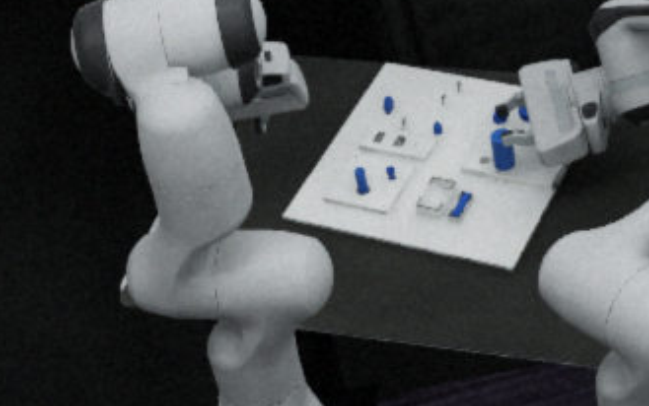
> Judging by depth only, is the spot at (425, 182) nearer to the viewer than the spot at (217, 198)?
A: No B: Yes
A
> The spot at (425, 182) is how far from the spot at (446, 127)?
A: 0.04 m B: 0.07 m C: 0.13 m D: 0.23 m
C
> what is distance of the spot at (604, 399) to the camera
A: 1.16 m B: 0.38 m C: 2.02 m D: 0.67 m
C
